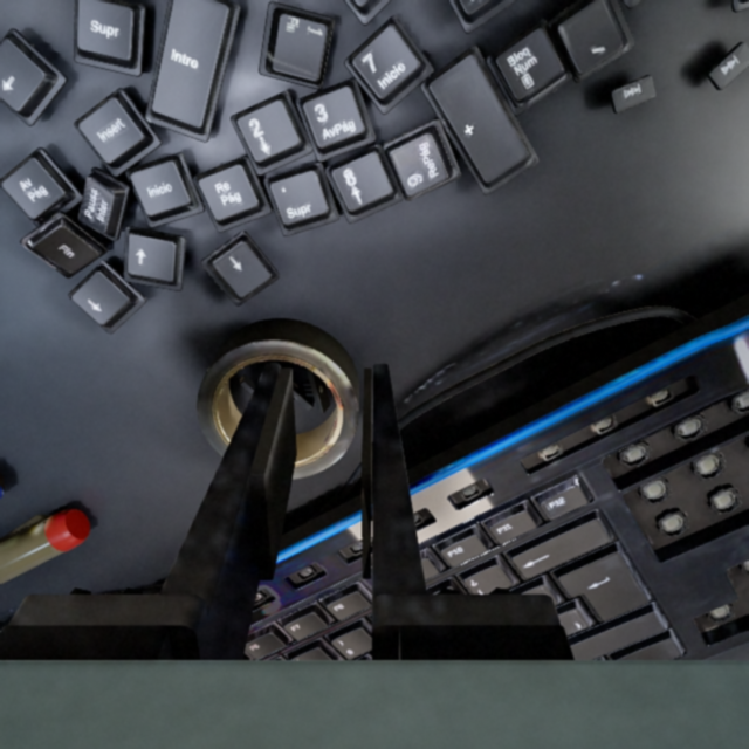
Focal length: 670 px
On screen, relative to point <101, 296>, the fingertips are lower.
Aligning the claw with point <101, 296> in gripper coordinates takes 7.1 centimetres to the left and 2.3 centimetres up.
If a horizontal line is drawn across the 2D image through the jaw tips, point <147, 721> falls below it.
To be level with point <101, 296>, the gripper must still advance 3.1 centimetres.
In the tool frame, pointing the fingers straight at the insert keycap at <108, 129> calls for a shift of 6.0 centimetres to the left and 7.2 centimetres up.
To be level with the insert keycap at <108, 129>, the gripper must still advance 3.1 centimetres.
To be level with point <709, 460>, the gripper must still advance 2.2 centimetres.
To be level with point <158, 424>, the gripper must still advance 4.0 centimetres.
